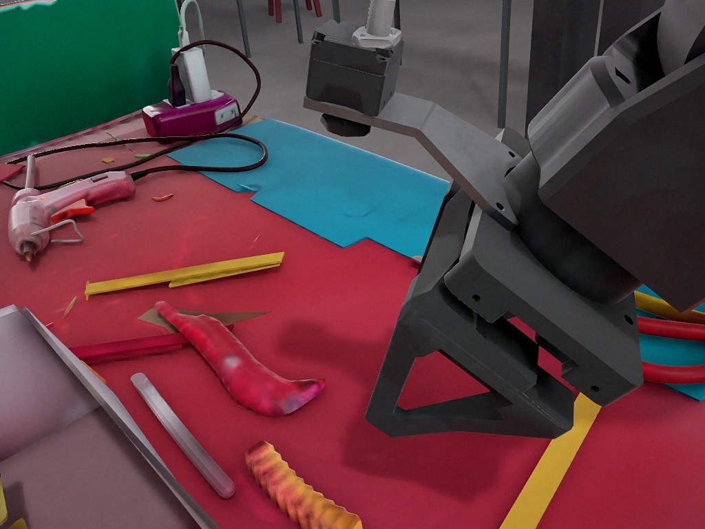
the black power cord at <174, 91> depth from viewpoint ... 70.7 cm
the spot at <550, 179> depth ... 17.2 cm
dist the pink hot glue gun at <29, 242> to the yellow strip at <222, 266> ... 16.7 cm
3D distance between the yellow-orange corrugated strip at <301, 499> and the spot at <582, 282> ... 16.5 cm
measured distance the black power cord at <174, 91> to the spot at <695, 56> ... 63.8 cm
